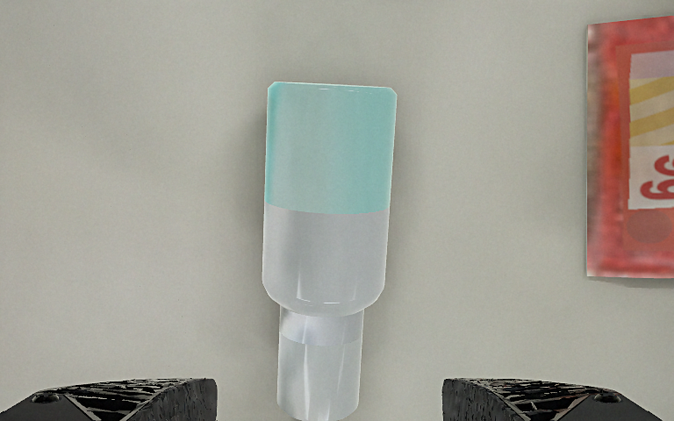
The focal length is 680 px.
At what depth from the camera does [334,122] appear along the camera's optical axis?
189 millimetres

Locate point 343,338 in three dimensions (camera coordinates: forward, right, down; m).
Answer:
(0.210, 0.002, 0.039)

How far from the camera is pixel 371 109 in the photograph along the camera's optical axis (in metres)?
0.192

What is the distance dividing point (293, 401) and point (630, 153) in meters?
0.135

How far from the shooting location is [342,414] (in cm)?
21.6

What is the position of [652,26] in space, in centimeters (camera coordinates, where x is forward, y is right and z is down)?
(21.9, 10.1, -5.9)

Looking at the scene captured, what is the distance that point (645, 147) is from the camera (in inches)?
8.66

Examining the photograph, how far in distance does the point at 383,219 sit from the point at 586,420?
9.8cm

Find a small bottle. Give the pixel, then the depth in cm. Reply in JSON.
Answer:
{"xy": [345, 235], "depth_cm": 19.6}

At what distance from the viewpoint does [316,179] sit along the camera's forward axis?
0.192 metres

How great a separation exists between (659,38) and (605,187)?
1.98 inches

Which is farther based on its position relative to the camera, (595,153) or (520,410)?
(595,153)

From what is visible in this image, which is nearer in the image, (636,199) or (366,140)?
(366,140)

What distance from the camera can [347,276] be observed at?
7.84 inches

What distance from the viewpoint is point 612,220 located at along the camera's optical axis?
0.228 m

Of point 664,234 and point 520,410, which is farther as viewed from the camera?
point 664,234

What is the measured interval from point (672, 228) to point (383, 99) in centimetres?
10.8

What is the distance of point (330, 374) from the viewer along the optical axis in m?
0.210
